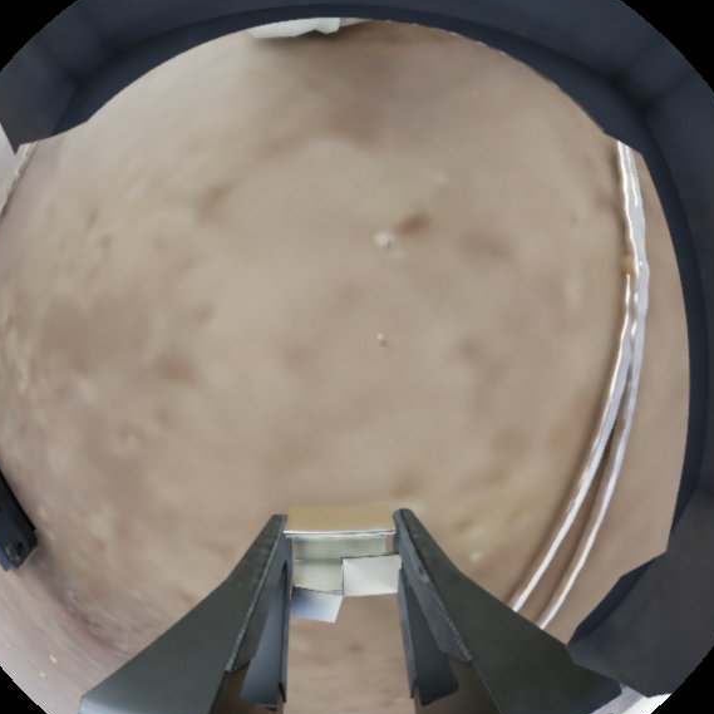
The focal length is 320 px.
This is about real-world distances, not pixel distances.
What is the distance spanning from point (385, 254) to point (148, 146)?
13.8 cm

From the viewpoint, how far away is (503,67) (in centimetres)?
12.2

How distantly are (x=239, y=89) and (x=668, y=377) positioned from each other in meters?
0.31

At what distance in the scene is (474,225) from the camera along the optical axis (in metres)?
0.13

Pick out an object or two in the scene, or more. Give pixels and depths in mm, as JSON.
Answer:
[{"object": "small silver metal bracket", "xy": [329, 572], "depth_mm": 87}]

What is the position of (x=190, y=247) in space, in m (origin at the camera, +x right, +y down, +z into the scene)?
(-0.072, -0.048, 0.119)

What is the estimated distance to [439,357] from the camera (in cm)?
12.8

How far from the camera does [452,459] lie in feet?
0.43

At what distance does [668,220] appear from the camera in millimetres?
9

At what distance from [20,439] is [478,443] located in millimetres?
274

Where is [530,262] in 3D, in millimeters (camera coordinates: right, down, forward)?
(81, -45, 129)

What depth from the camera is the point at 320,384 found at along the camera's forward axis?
0.412 feet

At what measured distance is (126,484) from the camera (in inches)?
4.80

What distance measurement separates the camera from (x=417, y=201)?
0.408ft

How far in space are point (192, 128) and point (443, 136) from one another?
0.12 meters
